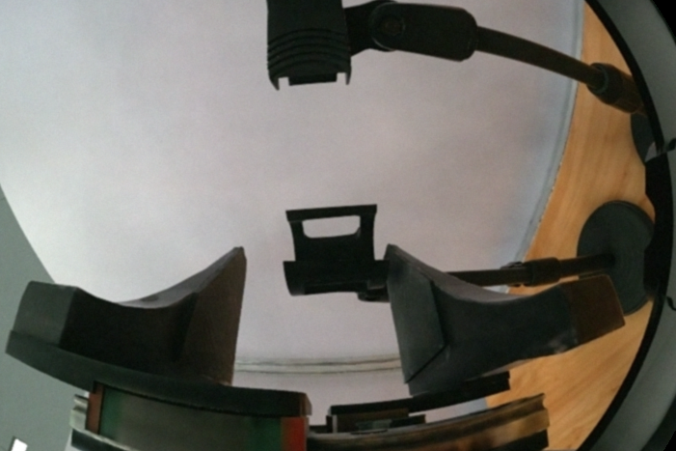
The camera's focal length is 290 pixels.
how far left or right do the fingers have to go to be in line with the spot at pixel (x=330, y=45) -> 0.4cm to the right
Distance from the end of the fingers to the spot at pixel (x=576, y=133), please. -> 33.5cm
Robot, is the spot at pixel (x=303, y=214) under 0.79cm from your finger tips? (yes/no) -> No
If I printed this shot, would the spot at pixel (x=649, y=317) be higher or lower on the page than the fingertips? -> Lower
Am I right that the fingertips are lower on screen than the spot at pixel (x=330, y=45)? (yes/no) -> Yes
